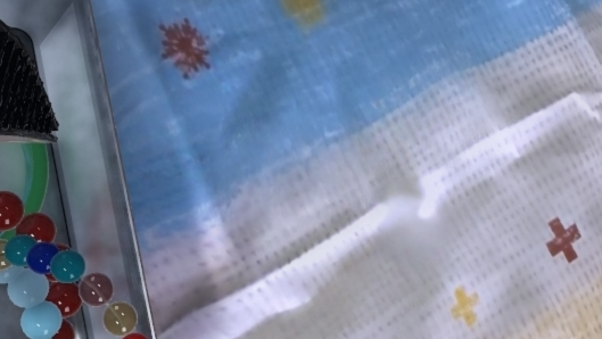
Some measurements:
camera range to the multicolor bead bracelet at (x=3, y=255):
8 in
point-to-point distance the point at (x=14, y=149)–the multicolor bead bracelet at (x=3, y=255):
2 in
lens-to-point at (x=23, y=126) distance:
6 in
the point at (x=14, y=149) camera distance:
10 in
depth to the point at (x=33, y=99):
7 in
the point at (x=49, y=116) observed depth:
7 in
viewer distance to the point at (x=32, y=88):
7 in
